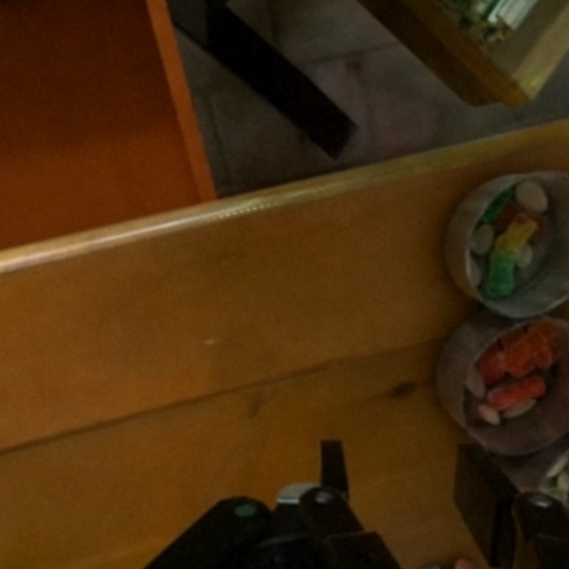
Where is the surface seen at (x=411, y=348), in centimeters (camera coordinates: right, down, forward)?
(6.5, 3.4, 25.3)

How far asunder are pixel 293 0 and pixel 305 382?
98.5cm

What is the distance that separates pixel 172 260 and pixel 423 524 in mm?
208

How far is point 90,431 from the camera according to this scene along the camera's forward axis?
0.783ft

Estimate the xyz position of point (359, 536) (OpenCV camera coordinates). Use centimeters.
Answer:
(1.5, 4.9, 9.0)

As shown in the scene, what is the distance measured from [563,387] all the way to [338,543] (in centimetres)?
21.8

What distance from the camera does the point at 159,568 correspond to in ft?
0.286

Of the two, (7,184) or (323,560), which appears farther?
(7,184)

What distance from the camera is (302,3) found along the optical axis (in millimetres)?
1052

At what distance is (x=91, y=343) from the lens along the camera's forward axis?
23.1 centimetres

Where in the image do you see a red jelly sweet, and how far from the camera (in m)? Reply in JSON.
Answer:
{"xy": [508, 398], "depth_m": 0.256}

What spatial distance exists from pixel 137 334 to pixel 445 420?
168mm

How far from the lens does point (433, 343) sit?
0.833ft

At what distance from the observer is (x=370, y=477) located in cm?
26.5

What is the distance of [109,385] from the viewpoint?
236 millimetres

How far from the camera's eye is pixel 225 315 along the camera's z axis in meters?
0.237

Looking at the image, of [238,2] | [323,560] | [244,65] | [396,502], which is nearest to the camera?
[323,560]
